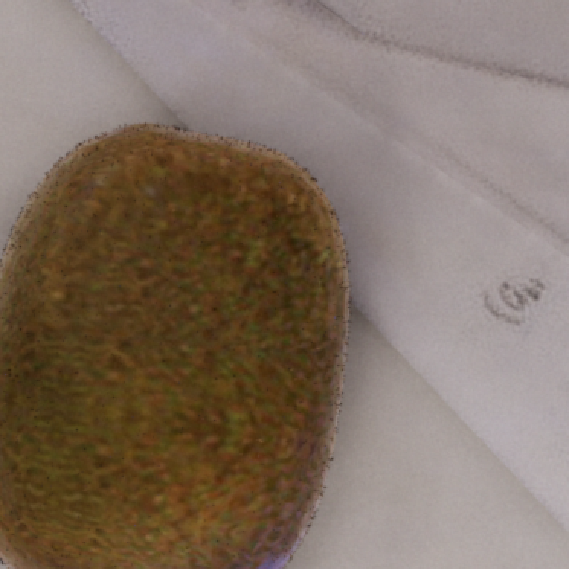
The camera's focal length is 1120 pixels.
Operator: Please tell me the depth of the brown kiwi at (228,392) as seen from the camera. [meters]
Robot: around 0.136 m
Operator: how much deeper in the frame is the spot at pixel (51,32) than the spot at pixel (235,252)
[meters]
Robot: around 0.059 m
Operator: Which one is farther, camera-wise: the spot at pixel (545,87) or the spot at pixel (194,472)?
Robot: the spot at pixel (545,87)
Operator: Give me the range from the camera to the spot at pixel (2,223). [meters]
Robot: around 0.194 m
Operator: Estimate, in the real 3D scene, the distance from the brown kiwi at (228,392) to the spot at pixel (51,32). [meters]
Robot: around 0.091 m
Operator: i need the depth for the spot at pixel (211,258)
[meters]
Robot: around 0.138 m
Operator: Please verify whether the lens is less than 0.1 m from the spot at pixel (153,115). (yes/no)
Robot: no
